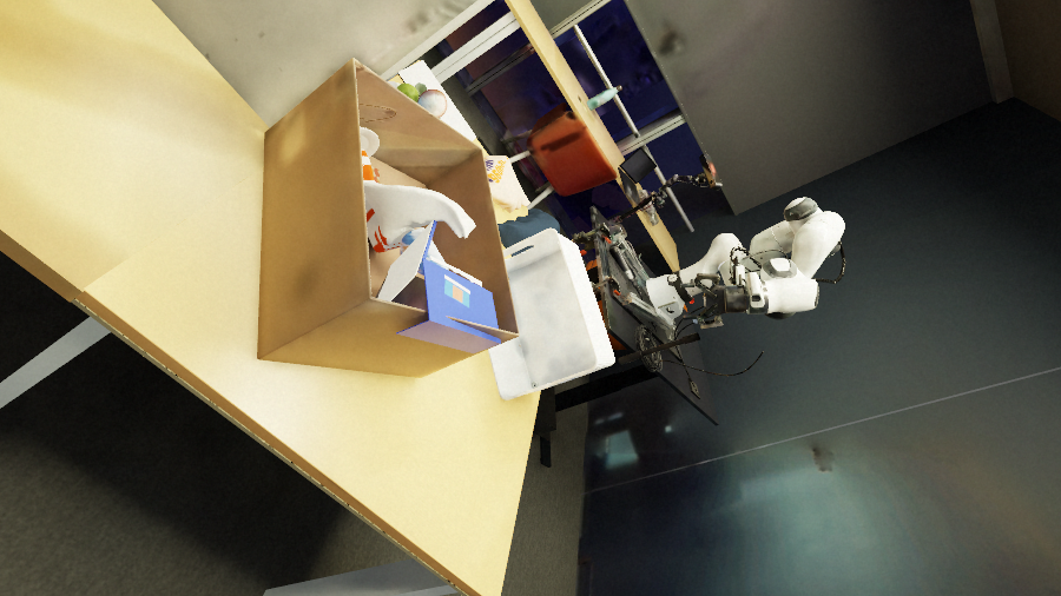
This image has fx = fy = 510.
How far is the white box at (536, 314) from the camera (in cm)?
143.9
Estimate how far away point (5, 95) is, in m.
0.672
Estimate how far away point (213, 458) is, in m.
1.378
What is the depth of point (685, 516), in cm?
242.3
